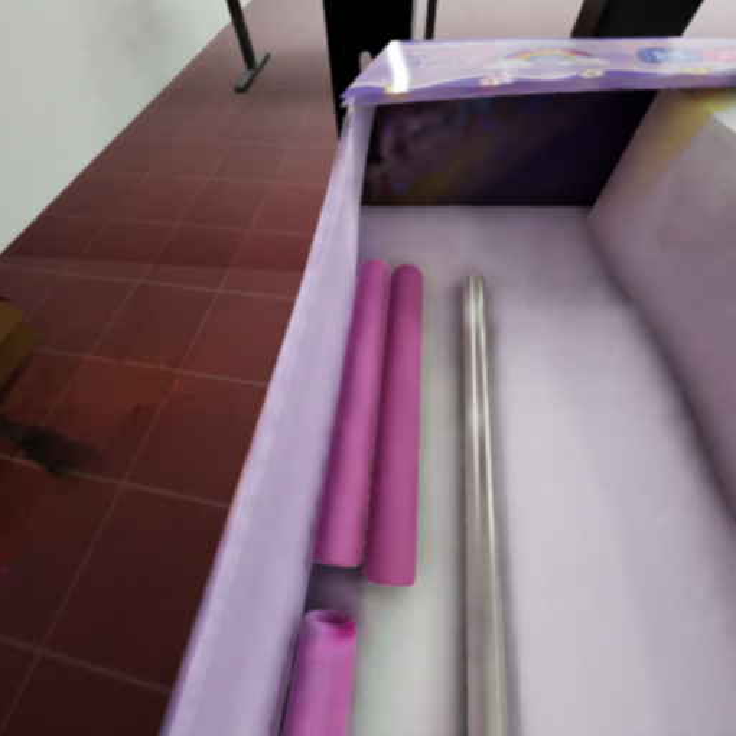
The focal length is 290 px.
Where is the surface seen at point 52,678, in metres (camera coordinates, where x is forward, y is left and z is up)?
(0.665, 0.731, -0.719)

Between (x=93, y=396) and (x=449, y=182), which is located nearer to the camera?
(x=449, y=182)

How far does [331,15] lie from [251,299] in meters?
1.108

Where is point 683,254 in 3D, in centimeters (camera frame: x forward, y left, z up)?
(9.5, -10.4, 3.8)

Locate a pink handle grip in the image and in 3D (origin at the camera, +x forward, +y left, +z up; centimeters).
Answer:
(396,498), at (7.5, -0.7, -3.4)

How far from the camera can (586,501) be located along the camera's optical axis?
8.4 centimetres

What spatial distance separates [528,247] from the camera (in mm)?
131

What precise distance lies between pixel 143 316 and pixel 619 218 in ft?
4.746

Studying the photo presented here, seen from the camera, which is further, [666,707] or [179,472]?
[179,472]

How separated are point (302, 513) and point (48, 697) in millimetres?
1163

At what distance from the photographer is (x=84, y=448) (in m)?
0.913

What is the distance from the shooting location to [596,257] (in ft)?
0.414

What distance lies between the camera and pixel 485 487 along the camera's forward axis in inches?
3.14

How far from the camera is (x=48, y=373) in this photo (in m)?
1.050

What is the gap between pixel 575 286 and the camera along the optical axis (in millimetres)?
120

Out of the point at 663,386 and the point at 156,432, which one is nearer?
the point at 663,386

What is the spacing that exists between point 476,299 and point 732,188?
0.072 metres

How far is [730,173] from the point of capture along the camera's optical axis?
81 millimetres
